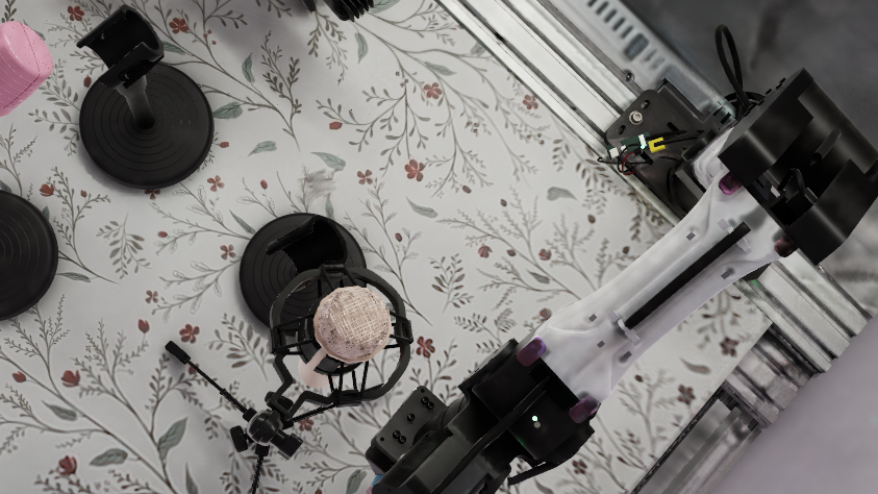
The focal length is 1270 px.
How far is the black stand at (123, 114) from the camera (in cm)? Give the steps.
Physical size: about 10.7 cm
Endpoints: (83, 146), (181, 71)
Apparent size = sqrt((181 - 83)^2 + (146 - 71)^2) = 123 px
Distance = focal length * physical size / apparent size = 1270 * 10.7 / 123 = 110.5 cm
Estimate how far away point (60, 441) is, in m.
1.08
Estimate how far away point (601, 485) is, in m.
1.17
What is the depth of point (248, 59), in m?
1.15
